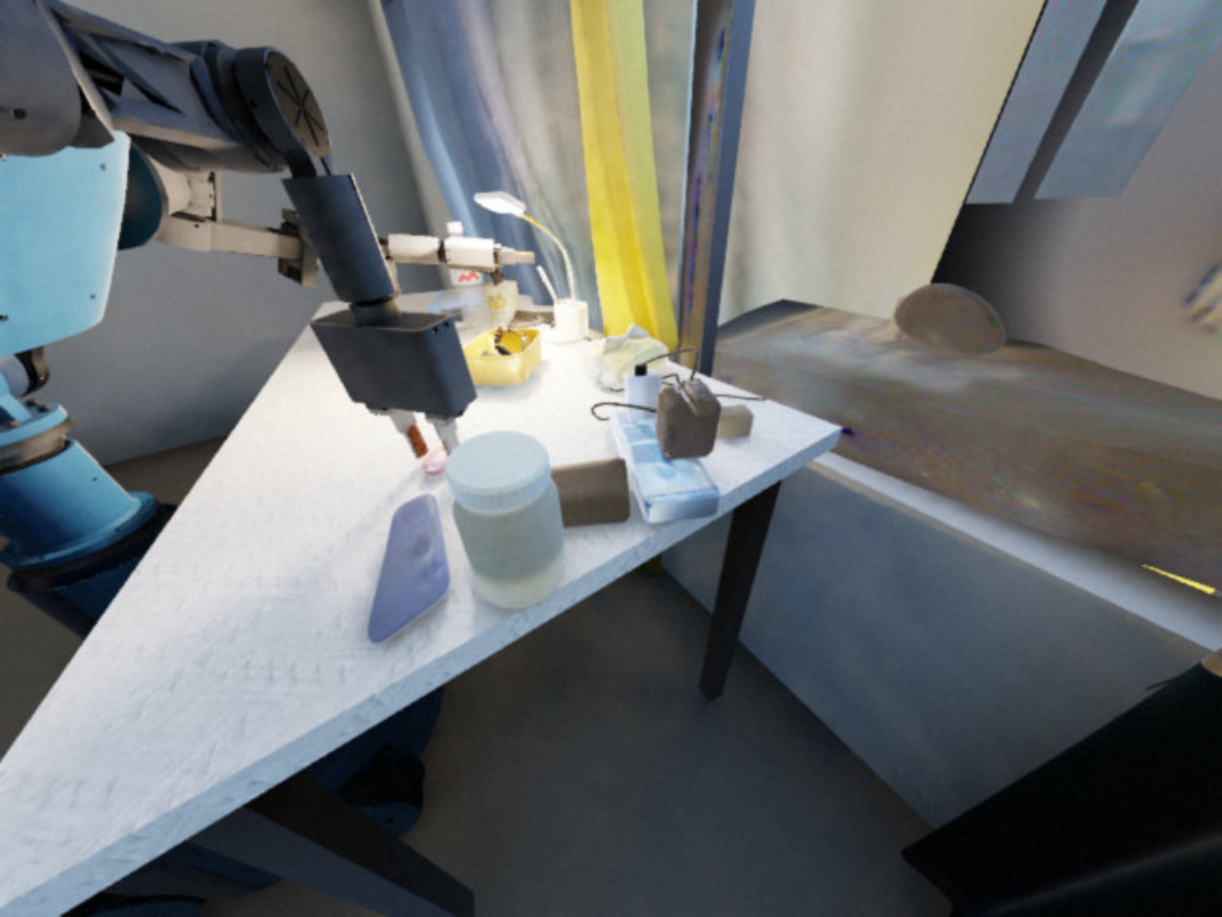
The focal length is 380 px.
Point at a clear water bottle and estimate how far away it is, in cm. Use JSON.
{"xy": [467, 296], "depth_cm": 86.9}
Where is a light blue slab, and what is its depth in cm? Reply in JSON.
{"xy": [638, 441], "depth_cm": 41.5}
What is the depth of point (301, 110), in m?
0.25
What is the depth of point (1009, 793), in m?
0.47
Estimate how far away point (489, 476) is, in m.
0.23
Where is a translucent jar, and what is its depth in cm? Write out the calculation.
Pixel: (498, 556)
Edge pixels: (467, 559), (564, 538)
Size in pixels = √((564 - 467)² + (559 - 538)²) = 99 px
Actual size ≈ 6.8 cm
Distance from the camera = focal length × actual size / size in pixels = 380 × 6.8 / 99 = 26.1 cm
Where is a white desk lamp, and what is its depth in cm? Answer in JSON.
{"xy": [576, 316], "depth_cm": 80.7}
